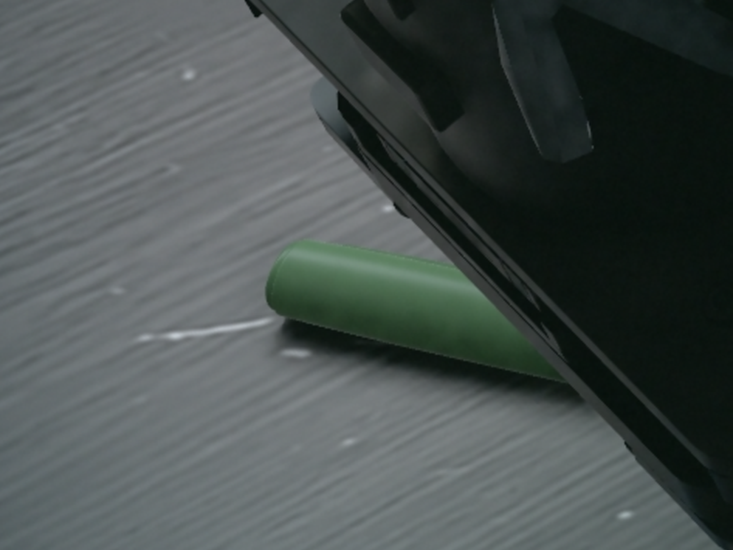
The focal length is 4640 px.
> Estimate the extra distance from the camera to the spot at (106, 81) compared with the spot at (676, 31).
32.1 centimetres
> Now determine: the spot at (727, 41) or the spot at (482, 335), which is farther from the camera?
The spot at (482, 335)
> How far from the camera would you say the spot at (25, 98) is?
75.1 centimetres
